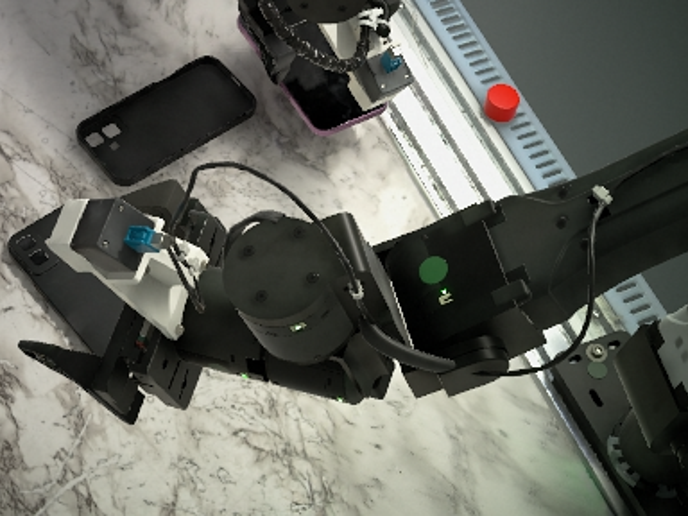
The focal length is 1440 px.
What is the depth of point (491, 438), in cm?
108.3
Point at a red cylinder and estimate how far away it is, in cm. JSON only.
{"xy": [502, 110], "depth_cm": 122.8}
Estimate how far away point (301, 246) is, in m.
0.709
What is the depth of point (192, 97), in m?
1.240
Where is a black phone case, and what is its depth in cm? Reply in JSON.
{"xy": [185, 111], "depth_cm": 123.1}
